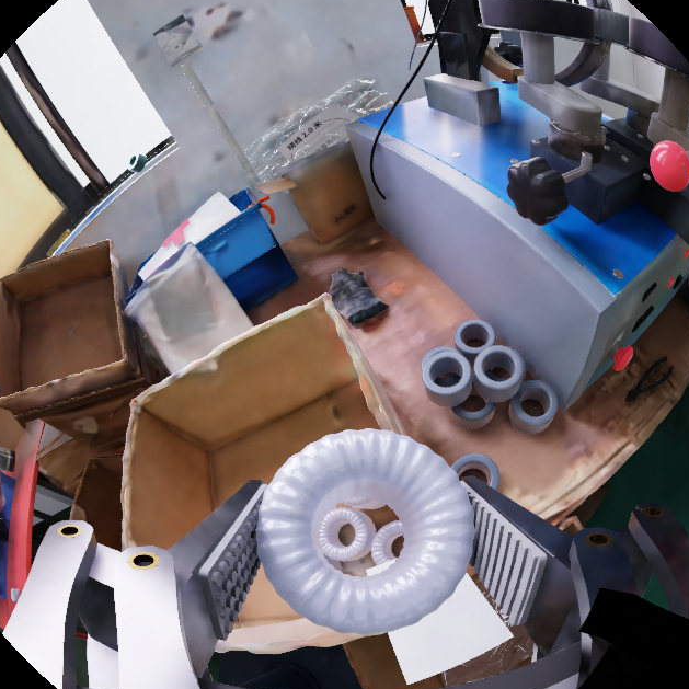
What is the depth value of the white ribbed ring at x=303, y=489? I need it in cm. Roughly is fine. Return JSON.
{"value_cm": 8}

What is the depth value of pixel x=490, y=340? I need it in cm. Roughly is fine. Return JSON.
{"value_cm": 39}

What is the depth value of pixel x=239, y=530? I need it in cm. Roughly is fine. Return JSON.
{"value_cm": 6}

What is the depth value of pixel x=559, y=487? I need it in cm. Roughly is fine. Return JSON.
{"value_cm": 28}

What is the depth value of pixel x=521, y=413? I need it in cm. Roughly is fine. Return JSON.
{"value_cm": 32}

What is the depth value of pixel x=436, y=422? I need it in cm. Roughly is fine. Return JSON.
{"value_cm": 39}

